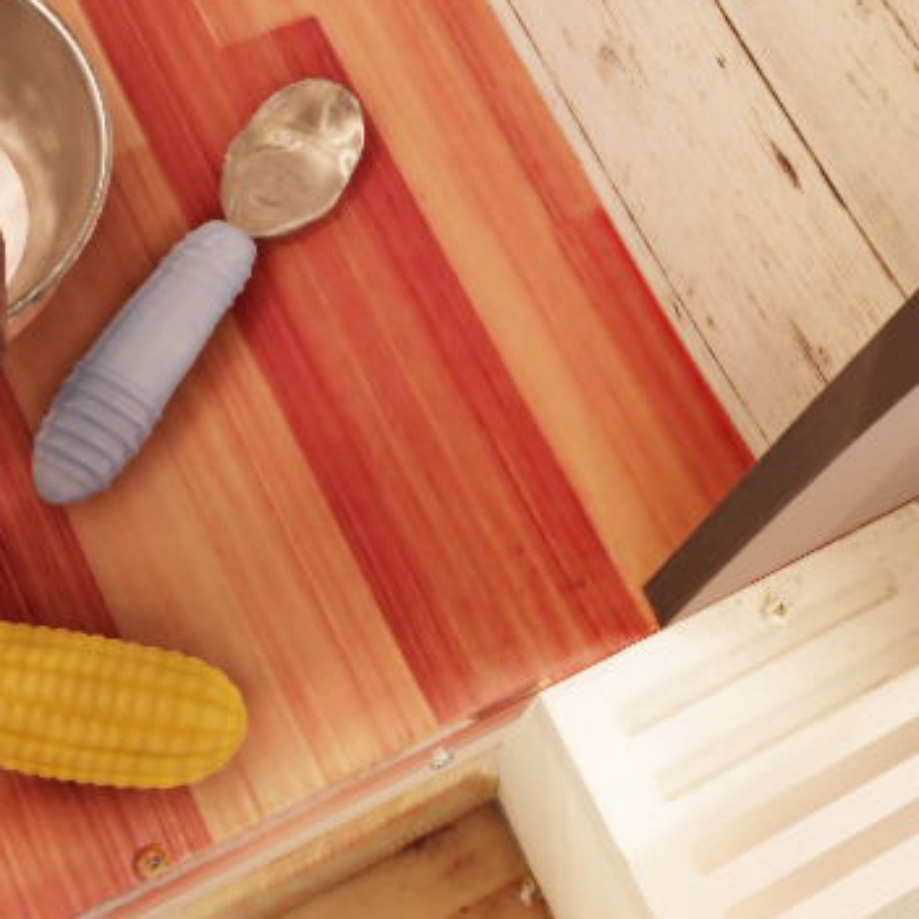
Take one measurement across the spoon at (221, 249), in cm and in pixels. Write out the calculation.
Real size ~ 13.5 cm
Edges: (34, 485), (348, 91)
Size in the image = sqrt((348 - 34)**2 + (485 - 91)**2) = 504 px
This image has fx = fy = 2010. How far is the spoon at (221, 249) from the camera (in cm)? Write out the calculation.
Depth = focal length * real size / size in the image = 2010 * 13.5 / 504 = 53.8 cm
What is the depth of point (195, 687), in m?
0.46
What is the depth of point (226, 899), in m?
0.53
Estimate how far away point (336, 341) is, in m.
0.53
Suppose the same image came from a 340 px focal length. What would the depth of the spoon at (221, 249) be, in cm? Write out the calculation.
Depth = focal length * real size / size in the image = 340 * 13.5 / 504 = 9.1 cm
